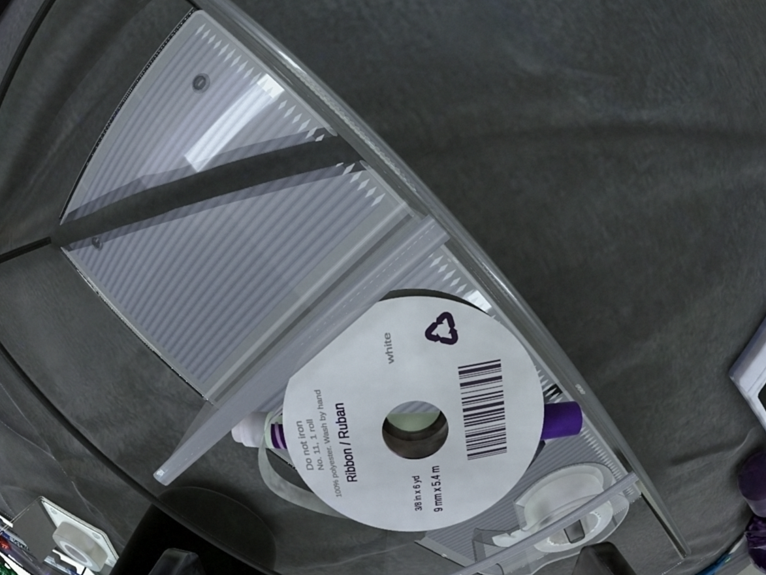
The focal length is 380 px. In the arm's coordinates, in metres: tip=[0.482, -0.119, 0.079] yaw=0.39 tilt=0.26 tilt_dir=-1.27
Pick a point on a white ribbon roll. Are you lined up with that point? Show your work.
White ribbon roll: at (489, 428)
Where the gripper would land: (392, 459)
Offset right in the image ≈ 0.029 m
Offset up in the image ≈ 0.010 m
Image right, in the arm's axes = (cos(yaw), sin(yaw)) = (cos(0.39), sin(0.39)) = (0.925, 0.380)
Image up, in the arm's axes = (-sin(yaw), cos(yaw)) = (-0.380, 0.925)
Move = offset right * image right + offset up * image up = 0.029 * (0.925, 0.380) + 0.010 * (-0.380, 0.925) = (0.023, 0.020) m
New position = tip + move = (0.482, -0.119) + (0.023, 0.020) = (0.505, -0.099) m
Distance to move = sqrt(0.023^2 + 0.020^2) = 0.030 m
Lined up (within 0.02 m)? 0.030 >= 0.02, so no
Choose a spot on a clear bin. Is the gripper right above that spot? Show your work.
Clear bin: at (58, 561)
Where the gripper would land: (392, 459)
Offset right in the image ≈ -0.248 m
Offset up in the image ≈ -0.155 m
Image right, in the arm's axes = (cos(yaw), sin(yaw)) = (cos(0.39), sin(0.39)) = (0.925, 0.380)
Image up, in the arm's axes = (-sin(yaw), cos(yaw)) = (-0.380, 0.925)
Move = offset right * image right + offset up * image up = -0.248 * (0.925, 0.380) + (-0.155) * (-0.380, 0.925) = (-0.171, -0.238) m
New position = tip + move = (0.482, -0.119) + (-0.171, -0.238) = (0.311, -0.357) m
Distance to move = sqrt((-0.171)^2 + (-0.238)^2) = 0.293 m
Lined up (within 0.02 m)? 0.293 >= 0.02, so no
